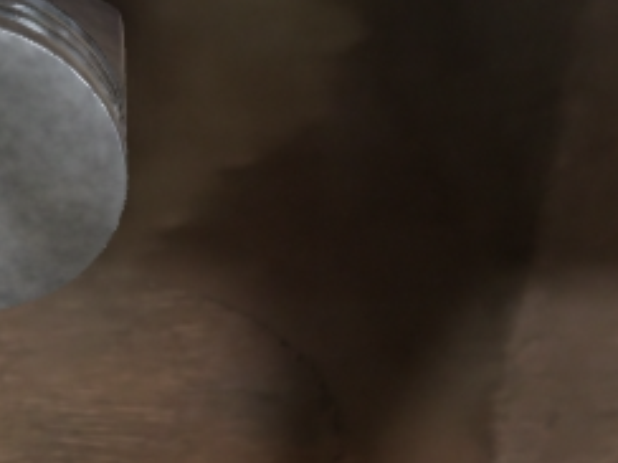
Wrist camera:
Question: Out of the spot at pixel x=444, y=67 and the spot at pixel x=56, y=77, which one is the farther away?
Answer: the spot at pixel x=444, y=67

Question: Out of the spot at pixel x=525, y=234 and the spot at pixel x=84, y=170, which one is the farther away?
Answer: the spot at pixel x=525, y=234

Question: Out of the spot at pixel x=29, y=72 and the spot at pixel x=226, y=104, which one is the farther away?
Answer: the spot at pixel x=226, y=104

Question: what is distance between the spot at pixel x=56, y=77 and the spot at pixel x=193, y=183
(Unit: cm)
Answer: 6.5cm

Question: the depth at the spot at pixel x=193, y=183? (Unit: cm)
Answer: 21.5cm

